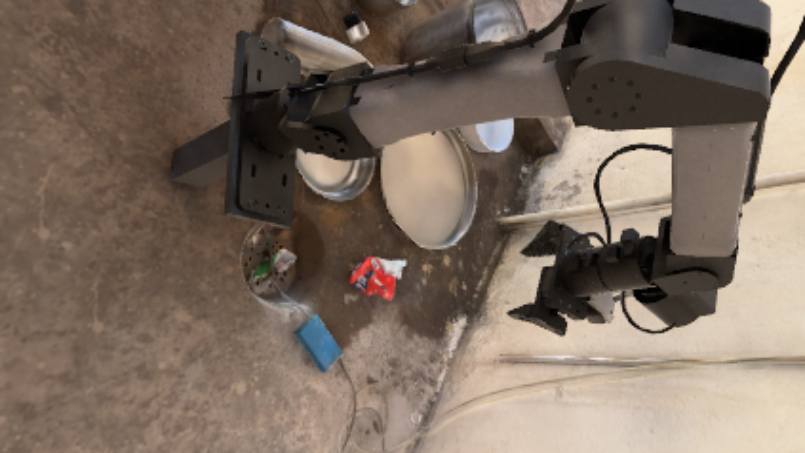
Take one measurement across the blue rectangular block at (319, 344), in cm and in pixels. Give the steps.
Real span: about 8.8 cm
Edge pixels: (303, 321), (332, 363)
Apparent span = sqrt((332 - 303)^2 + (363 - 321)^2) = 51 px
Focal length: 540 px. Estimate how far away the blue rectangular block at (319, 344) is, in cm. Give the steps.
Distance from the camera = focal length * real span / apparent span = 540 * 8.8 / 51 = 93.2 cm
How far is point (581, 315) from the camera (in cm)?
67.8
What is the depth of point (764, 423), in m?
0.719
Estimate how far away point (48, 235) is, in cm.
63.4
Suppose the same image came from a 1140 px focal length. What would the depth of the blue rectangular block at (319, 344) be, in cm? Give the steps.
Distance from the camera = focal length * real span / apparent span = 1140 * 8.8 / 51 = 196.7 cm
